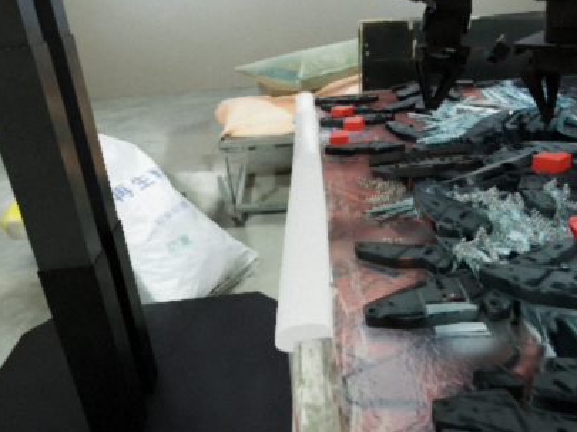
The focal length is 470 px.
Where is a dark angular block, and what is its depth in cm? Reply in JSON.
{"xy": [496, 374], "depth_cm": 30.3}
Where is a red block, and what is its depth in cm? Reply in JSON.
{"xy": [560, 157], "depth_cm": 55.7}
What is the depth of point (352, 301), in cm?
39.9
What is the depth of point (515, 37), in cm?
107.6
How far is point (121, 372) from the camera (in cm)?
75.1
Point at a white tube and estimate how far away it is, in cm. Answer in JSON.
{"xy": [305, 210], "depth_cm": 52.8}
